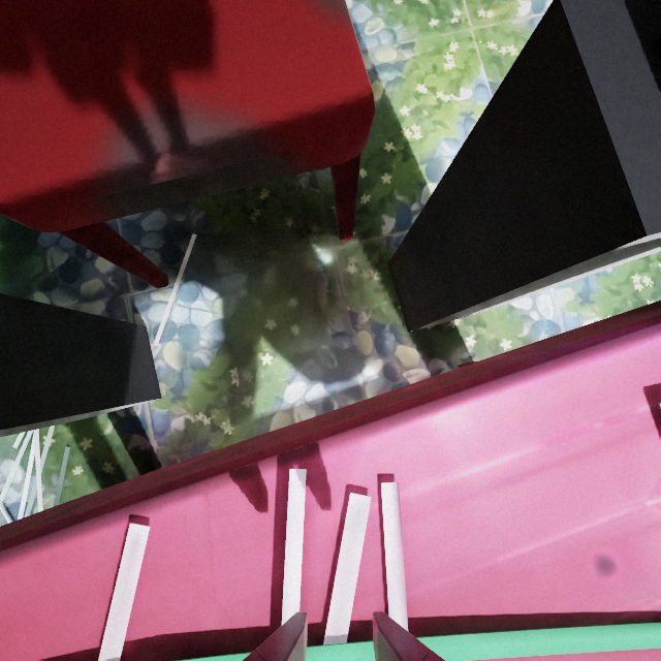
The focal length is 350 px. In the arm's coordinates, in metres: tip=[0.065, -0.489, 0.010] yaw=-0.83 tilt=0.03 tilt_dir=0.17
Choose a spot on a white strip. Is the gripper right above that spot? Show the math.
White strip: at (336, 610)
Going straight down, the gripper lands at: (337, 588)
Gap right in the picture ≈ 0.000 m
Gap up in the picture ≈ -0.009 m
Picture right, in the arm's axes = (cos(yaw), sin(yaw)) = (cos(-0.83), sin(-0.83)) = (0.675, -0.738)
Picture up, in the arm's axes = (-sin(yaw), cos(yaw)) = (0.738, 0.675)
Move = gap right · picture right + gap up · picture up = 0.000 · (0.675, -0.738) + (-0.009) · (0.738, 0.675) = (-0.007, -0.006) m
Target = tip + move = (0.065, -0.489) + (-0.007, -0.006) = (0.058, -0.495) m
Length of the move = √((-0.007)² + (-0.006)²) = 0.009 m
Lined up (within 0.02 m)? 0.009 < 0.02, so yes
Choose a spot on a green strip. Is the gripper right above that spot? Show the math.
Green strip: at (528, 640)
Going straight down, the gripper lands at: (337, 588)
Gap right in the picture ≈ 0.081 m
Gap up in the picture ≈ -0.021 m
Picture right, in the arm's axes = (cos(yaw), sin(yaw)) = (cos(-0.83), sin(-0.83)) = (0.675, -0.738)
Picture up, in the arm's axes = (-sin(yaw), cos(yaw)) = (0.738, 0.675)
Move = gap right · picture right + gap up · picture up = 0.081 · (0.675, -0.738) + (-0.021) · (0.738, 0.675) = (0.039, -0.074) m
Target = tip + move = (0.065, -0.489) + (0.039, -0.074) = (0.104, -0.563) m
Length of the move = √(0.039² + (-0.074)²) = 0.084 m
Lined up (within 0.02 m)? 0.084 ≥ 0.02, so no
